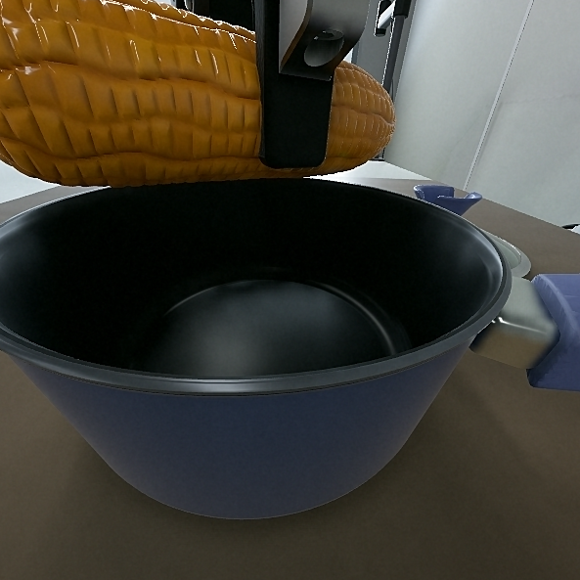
I need to know: is the spot at 145,181 over 3 cm from the camera? Yep.
How far back from the lens is the spot at 400,255? 14.7 cm.
I'd like the distance from the camera to the spot at 482,554. 7.8 cm.
Which is the more distant of the spot at 85,250 and the spot at 401,224? The spot at 401,224.
Where along the depth axis is the spot at 153,202, counting from the camera? 14.8 cm.
What's the depth to the spot at 273,364? 13.3 cm.
how far apart the spot at 145,181 and the spot at 153,202 8.8 cm.
